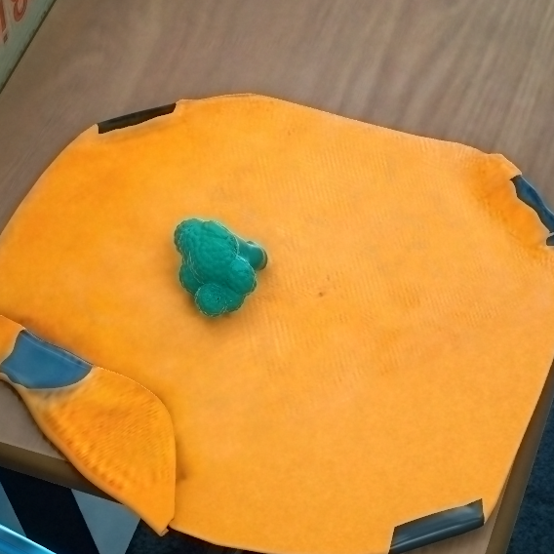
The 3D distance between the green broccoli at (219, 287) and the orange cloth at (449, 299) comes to 4.8 inches.
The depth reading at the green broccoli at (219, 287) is 41.2 inches.
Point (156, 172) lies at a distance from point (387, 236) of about 5.1 inches.
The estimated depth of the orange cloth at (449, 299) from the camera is 42.3 inches.
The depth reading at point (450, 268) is 42.9 inches.
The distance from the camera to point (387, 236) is 43.4 inches.
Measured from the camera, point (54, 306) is 41.8 inches away.
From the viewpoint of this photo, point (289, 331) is 41.6 inches away.
